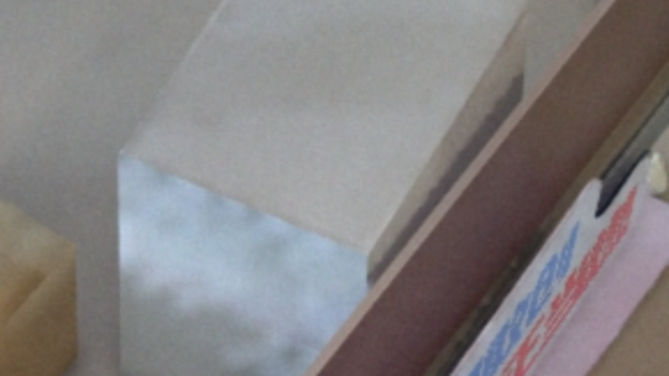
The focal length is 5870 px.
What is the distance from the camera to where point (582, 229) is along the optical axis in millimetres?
4659

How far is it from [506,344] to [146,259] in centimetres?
29.0

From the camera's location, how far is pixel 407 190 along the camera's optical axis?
4.50 m

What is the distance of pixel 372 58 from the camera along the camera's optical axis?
4578 mm

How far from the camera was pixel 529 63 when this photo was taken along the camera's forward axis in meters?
4.96

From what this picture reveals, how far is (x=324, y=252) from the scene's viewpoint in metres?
4.48

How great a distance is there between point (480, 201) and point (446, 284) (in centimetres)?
7.1

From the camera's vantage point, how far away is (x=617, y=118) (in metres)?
4.73

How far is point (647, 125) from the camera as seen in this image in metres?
4.77

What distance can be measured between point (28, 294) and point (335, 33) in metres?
0.32

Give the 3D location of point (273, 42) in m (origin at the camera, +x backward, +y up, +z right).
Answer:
(-4.586, 0.113, -0.048)

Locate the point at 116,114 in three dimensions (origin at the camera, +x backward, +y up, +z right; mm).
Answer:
(-4911, 62, -182)

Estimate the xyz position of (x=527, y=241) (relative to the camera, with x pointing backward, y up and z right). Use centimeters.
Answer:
(-466.7, -4.2, 15.3)

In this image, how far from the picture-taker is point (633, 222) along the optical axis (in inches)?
189.94

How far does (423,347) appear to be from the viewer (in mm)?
4553
